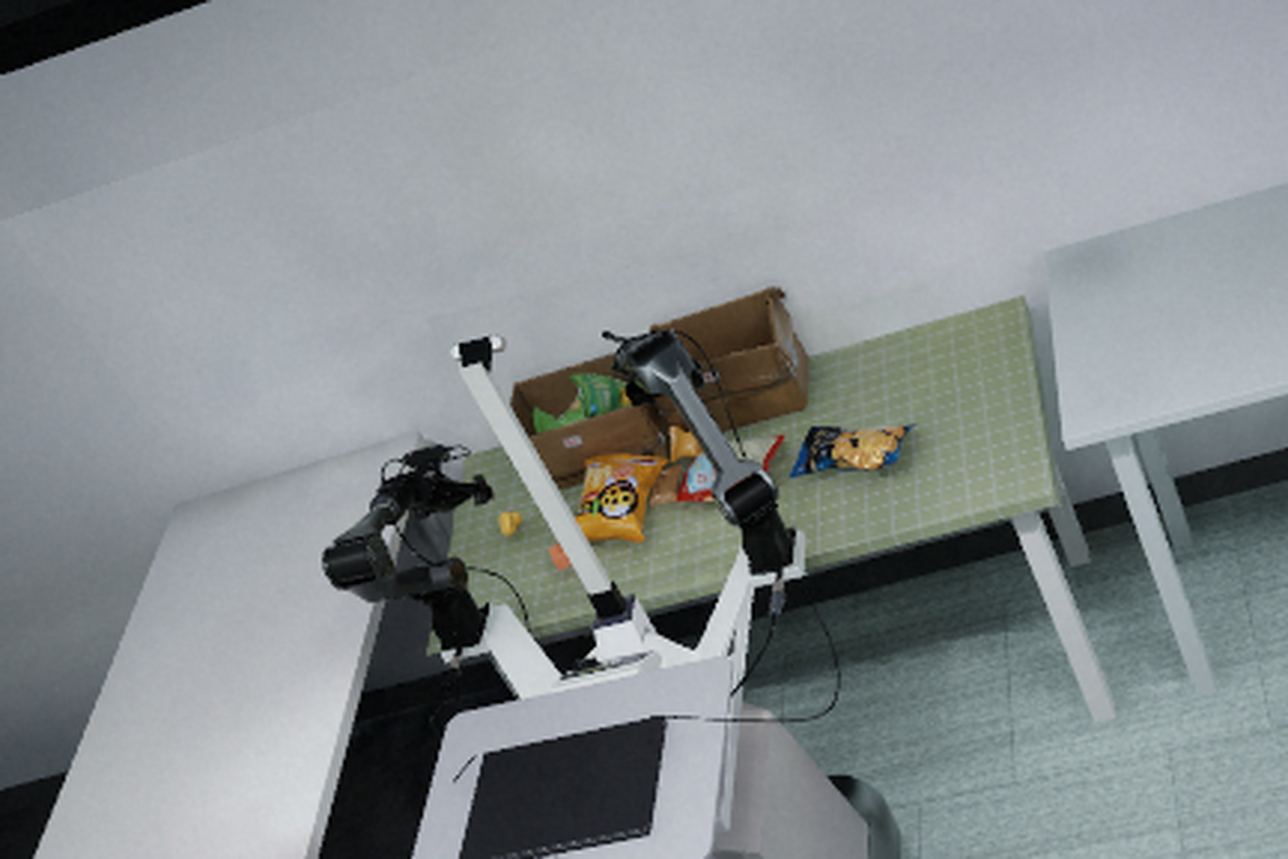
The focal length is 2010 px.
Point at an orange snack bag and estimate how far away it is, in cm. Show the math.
Location: (612, 514)
Edges: (582, 492), (646, 503)
Size in the image = √((646 - 582)² + (503 - 492)²) = 65 px
Physical size ≈ 12.8 cm
Distance from the camera = focal length · physical size / size in the image = 2010 · 12.8 / 65 = 395.8 cm
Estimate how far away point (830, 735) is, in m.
4.197
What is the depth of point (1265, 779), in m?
3.695
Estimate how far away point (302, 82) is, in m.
3.746
